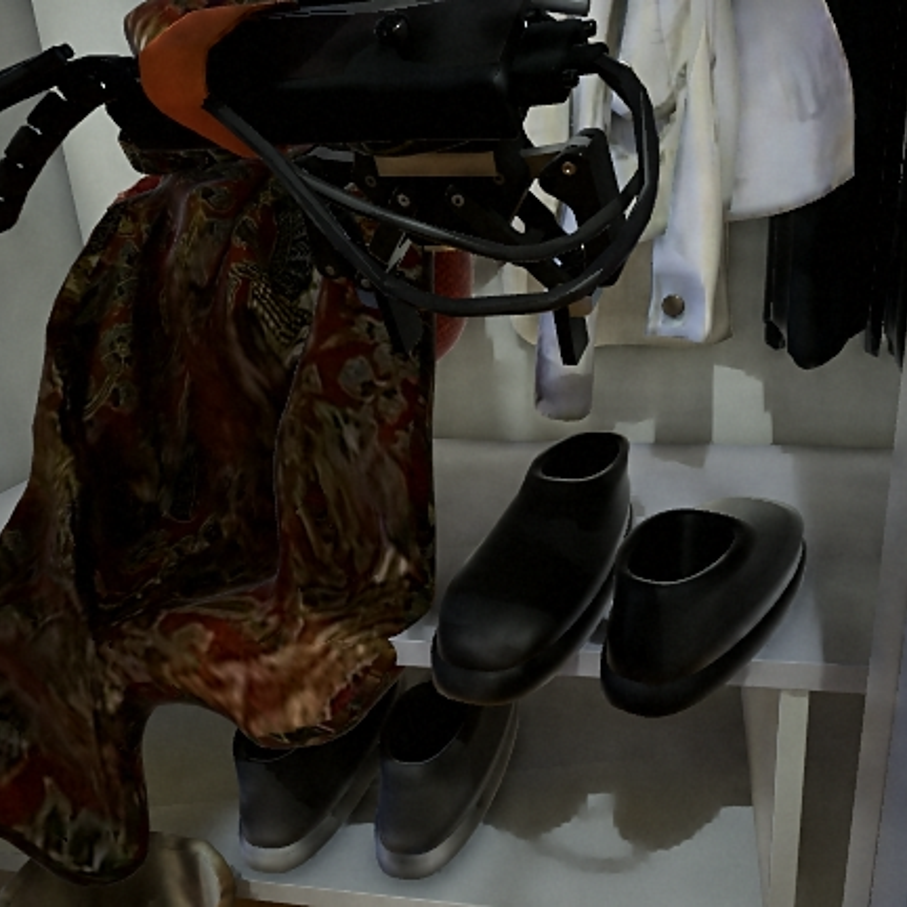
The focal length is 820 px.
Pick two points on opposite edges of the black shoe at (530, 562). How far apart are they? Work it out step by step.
Real size ≈ 8.8 cm
Opposite edges: (487, 533), (604, 613)
Size in the image = √((604 − 487)² + (613 − 533)²) = 142 px
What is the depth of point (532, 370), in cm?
82.2
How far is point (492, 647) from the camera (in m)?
0.43
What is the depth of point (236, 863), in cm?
60.6
